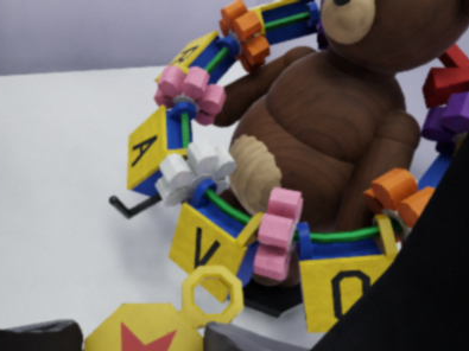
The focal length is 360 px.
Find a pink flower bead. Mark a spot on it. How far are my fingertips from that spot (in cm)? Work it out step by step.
Where the fingertips would meet: at (144, 315), depth: about 11.1 cm
Pink flower bead: at (276, 248), depth: about 17.0 cm
Ahead = object depth - fingertip depth = 17.0 - 11.1 = 5.9 cm
Right of the fingertips: about 5.4 cm
Down from the fingertips: about -1.1 cm
Total distance = sqrt(ahead^2 + right^2 + down^2) = sqrt(5.9^2 + 5.4^2 + (-1.1)^2) = 8.1 cm
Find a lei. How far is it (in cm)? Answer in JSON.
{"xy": [169, 144], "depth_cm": 22.1}
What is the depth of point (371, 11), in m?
0.162
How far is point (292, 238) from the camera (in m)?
0.175
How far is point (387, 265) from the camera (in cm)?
16.0
